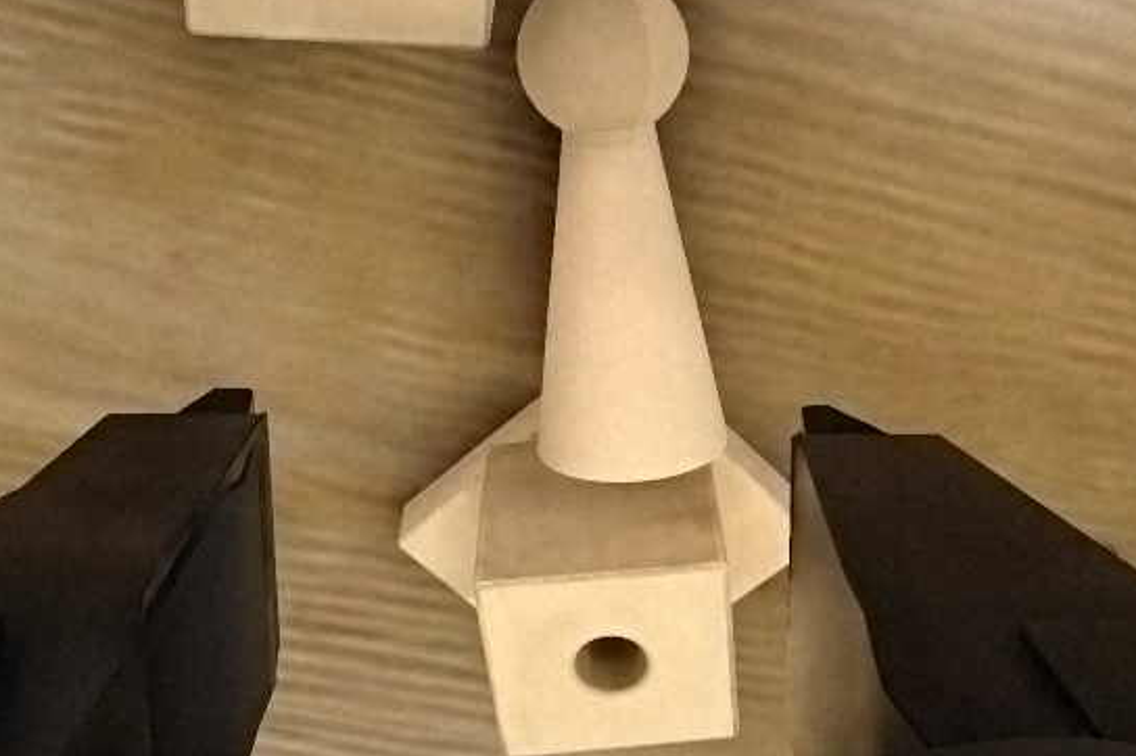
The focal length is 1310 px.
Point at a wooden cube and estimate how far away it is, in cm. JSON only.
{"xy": [564, 587], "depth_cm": 15.8}
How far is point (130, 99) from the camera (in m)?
0.17
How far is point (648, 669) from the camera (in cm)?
16.4
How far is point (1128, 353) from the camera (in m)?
0.19
